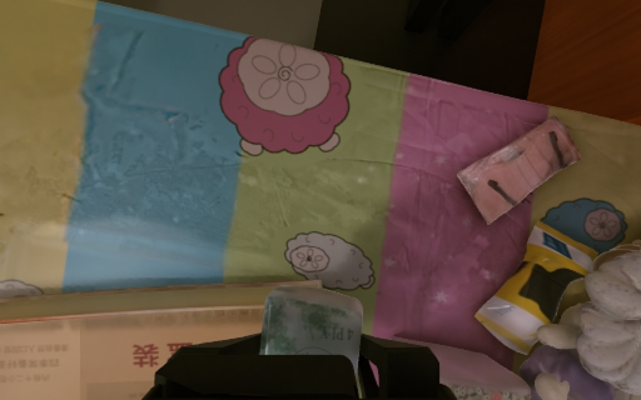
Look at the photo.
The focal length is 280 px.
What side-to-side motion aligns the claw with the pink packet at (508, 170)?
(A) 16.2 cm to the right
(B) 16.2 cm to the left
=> (A) 16.2 cm to the right
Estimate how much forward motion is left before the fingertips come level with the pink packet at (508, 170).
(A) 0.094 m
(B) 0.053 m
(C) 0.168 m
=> (B) 0.053 m
